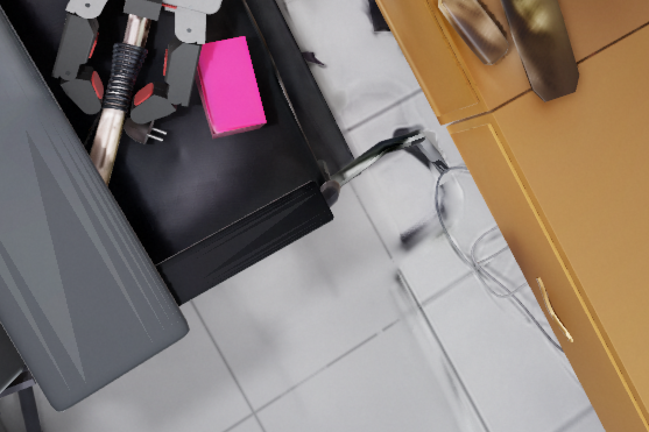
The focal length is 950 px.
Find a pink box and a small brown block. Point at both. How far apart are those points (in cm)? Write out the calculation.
Pink box: at (233, 78), depth ≈ 126.7 cm
Small brown block: at (484, 42), depth ≈ 112.9 cm
Difference in the image plane ≈ 32.4 cm
Depth difference = 126.7 - 112.9 = 13.8 cm
Straight-line distance = sqrt(difference in the image plane^2 + depth difference^2) = sqrt(32.4^2 + 13.8^2) = 35.2 cm
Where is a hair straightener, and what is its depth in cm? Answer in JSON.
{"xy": [124, 65], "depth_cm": 122.5}
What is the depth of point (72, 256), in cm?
107.5
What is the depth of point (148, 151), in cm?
130.4
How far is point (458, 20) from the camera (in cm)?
112.3
